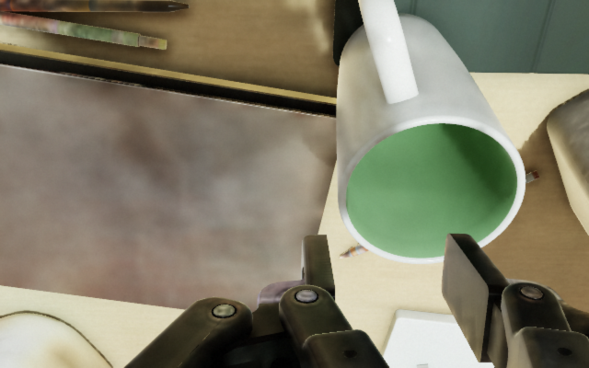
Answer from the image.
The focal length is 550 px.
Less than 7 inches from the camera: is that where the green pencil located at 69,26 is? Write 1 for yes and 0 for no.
0

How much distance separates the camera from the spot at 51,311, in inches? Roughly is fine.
approx. 22 inches

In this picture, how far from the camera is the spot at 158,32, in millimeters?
approx. 382 millimeters

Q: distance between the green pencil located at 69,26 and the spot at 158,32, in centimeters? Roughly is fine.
approx. 6 centimeters

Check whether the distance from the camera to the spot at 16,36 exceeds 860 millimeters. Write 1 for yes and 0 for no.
0

